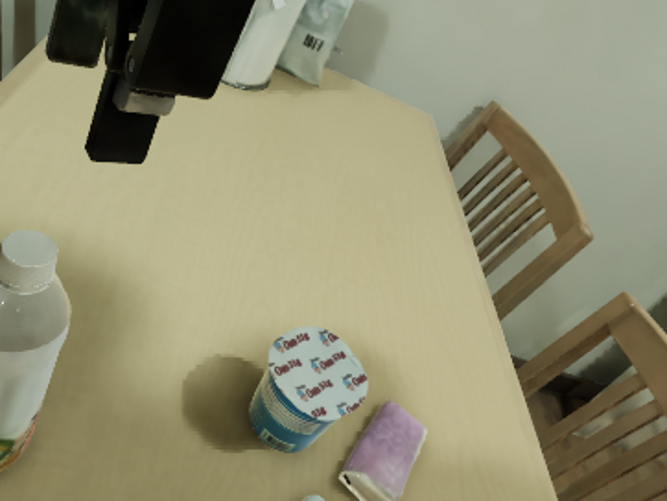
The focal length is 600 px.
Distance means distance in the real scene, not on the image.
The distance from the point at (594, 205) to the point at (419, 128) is 25.1 inches.
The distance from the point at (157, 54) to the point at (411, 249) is 30.5 inches.
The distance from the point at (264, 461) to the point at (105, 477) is 5.4 inches.
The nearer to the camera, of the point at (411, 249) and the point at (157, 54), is the point at (157, 54).
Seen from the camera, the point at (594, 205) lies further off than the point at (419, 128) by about 12.8 inches.
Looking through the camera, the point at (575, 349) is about 38.6 inches away.
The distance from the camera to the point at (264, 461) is 22.2 inches.
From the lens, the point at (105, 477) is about 19.4 inches away.
